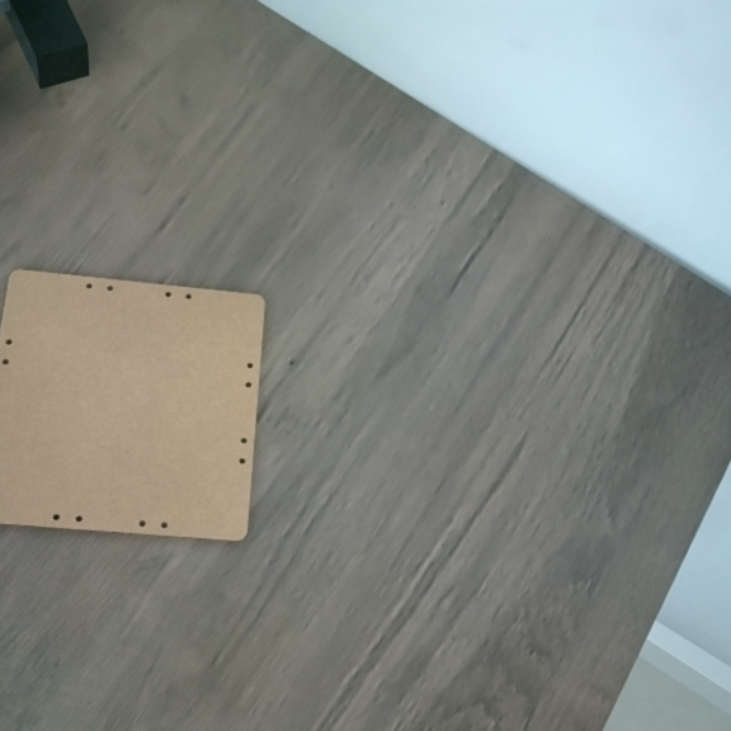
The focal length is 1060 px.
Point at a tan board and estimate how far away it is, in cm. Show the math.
Pixel: (108, 366)
Edges: (107, 531), (127, 280)
Size in the image = sqrt((127 - 107)**2 + (531 - 280)**2) = 252 px
Real size ~ 14.8 cm
Distance from the camera = focal length * real size / size in the image = 1060 * 14.8 / 252 = 62.3 cm
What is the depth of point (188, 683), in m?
0.56
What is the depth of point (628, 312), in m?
0.68
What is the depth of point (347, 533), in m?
0.60
